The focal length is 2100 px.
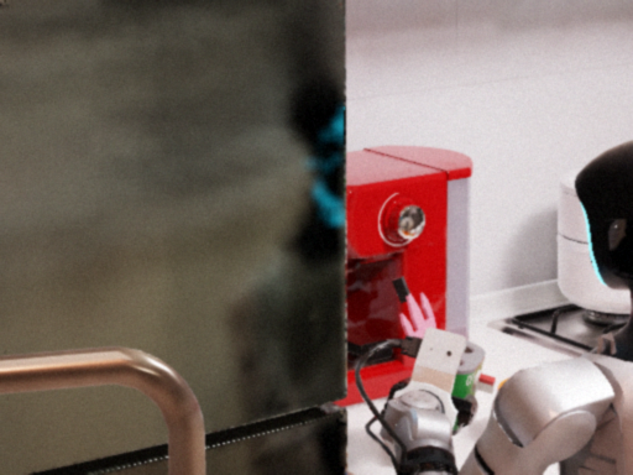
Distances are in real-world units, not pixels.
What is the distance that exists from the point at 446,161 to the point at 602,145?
1.542 feet

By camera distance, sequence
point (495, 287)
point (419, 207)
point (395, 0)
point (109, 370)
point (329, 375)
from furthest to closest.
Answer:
point (495, 287) → point (395, 0) → point (419, 207) → point (329, 375) → point (109, 370)

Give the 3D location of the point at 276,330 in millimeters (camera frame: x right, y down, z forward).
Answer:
(-39, 91, 2052)

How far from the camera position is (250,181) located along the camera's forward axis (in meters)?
1.998

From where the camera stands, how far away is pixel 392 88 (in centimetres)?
283.8

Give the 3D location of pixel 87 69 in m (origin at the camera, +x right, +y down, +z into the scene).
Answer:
(-0.204, -0.149, 1.872)

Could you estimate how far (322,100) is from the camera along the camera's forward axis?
6.676 feet

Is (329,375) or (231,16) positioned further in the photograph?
(329,375)

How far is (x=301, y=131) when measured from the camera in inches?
79.73

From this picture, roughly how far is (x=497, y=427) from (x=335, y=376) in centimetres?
21.4

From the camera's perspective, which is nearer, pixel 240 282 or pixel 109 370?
pixel 109 370

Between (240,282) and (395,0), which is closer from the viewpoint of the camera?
(240,282)

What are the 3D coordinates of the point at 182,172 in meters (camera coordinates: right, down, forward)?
(-0.124, -0.060, 1.950)

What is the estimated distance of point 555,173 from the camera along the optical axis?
3.035 meters

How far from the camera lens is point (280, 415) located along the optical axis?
2.075 m

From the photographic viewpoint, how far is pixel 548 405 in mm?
1932

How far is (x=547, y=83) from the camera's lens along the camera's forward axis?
2992 mm

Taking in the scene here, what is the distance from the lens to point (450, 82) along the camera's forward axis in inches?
113.89

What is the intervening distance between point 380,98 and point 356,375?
2.239 feet

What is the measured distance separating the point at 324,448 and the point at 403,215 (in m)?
0.516

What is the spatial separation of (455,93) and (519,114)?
123 mm

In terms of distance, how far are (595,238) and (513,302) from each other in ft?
3.353

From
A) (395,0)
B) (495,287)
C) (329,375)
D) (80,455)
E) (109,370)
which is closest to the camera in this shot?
(109,370)
